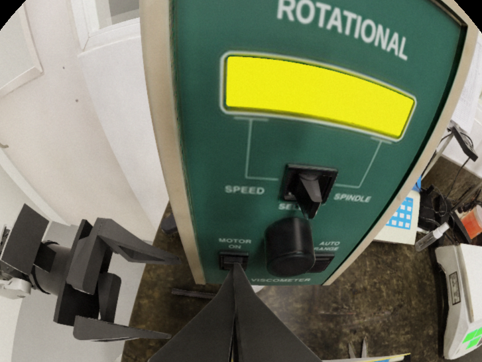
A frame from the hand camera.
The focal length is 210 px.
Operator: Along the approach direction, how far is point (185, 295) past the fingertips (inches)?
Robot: 5.5 inches
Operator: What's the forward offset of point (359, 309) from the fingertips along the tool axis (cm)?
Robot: 11.3 centimetres
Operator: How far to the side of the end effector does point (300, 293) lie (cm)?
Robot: right: 10.9 centimetres
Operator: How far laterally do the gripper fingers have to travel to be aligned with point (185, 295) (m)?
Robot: left: 0.091 metres
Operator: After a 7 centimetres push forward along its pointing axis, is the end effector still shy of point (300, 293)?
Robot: yes
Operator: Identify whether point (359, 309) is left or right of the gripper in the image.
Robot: right
